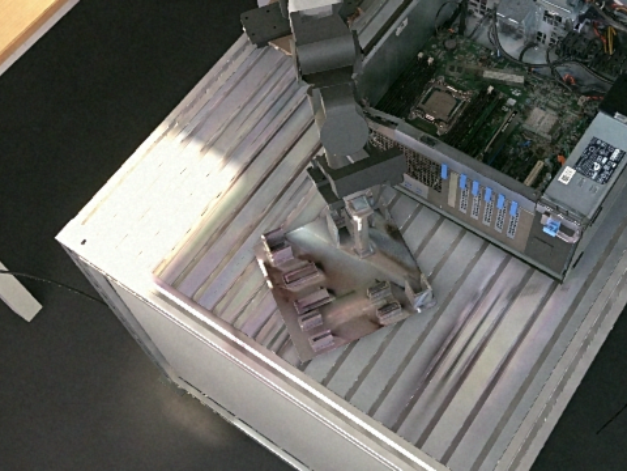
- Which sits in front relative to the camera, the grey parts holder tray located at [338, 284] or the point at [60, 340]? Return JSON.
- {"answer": "grey parts holder tray located at [338, 284]"}
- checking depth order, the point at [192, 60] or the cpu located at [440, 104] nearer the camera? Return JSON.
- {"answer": "cpu located at [440, 104]"}
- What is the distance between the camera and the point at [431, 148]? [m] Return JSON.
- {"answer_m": 1.19}
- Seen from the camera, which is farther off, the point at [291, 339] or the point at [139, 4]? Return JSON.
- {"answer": "point at [139, 4]"}
